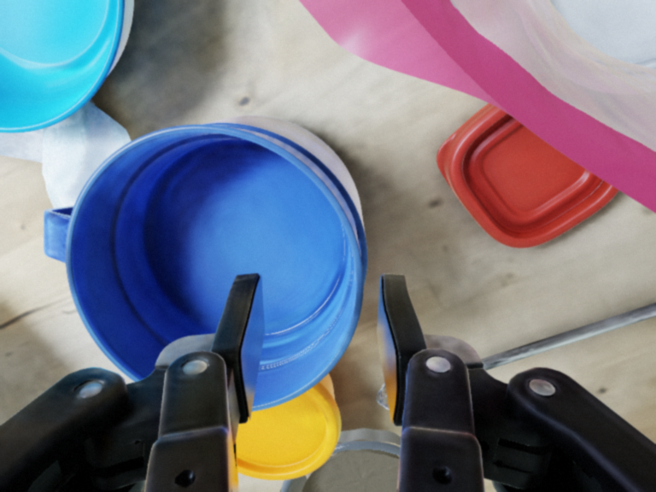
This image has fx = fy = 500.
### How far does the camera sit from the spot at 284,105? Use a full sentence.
The spot at 284,105 lies at roughly 8.9 inches from the camera.

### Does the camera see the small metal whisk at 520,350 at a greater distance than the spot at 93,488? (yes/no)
yes

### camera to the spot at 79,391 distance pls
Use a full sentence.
From the lens, the spot at 79,391 is about 3.6 inches away.

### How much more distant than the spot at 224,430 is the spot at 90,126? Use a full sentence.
Along the optical axis, the spot at 90,126 is offset behind the spot at 224,430 by 5.6 inches.

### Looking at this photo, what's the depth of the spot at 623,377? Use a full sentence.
The depth of the spot at 623,377 is 10.4 inches.

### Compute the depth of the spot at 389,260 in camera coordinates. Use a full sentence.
The spot at 389,260 sits 9.9 inches from the camera.

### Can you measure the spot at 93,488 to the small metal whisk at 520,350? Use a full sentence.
The distance from the spot at 93,488 to the small metal whisk at 520,350 is 8.6 inches.

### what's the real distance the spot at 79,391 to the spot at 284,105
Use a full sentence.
Going straight from the spot at 79,391 to the spot at 284,105 covers 6.5 inches.

